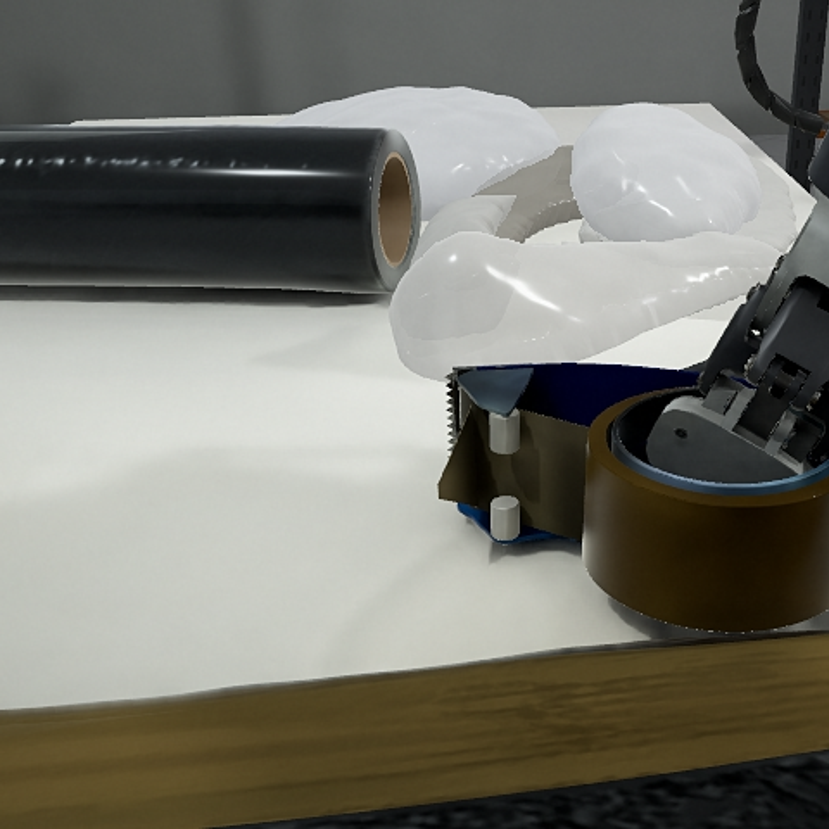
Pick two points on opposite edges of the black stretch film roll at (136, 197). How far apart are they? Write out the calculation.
Actual size ≈ 10.4 cm
Opposite edges: (134, 286), (138, 126)
Size in the image = √((138 - 134)² + (286 - 126)²) = 160 px
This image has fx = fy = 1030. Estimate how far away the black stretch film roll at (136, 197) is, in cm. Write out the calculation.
Distance from the camera = focal length × actual size / size in the image = 1030 × 10.4 / 160 = 67.0 cm
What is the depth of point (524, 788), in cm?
22.3
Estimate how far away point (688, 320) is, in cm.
62.5
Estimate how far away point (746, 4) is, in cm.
35.6
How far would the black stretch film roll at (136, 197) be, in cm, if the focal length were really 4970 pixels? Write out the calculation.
Distance from the camera = focal length × actual size / size in the image = 4970 × 10.4 / 160 = 323.1 cm
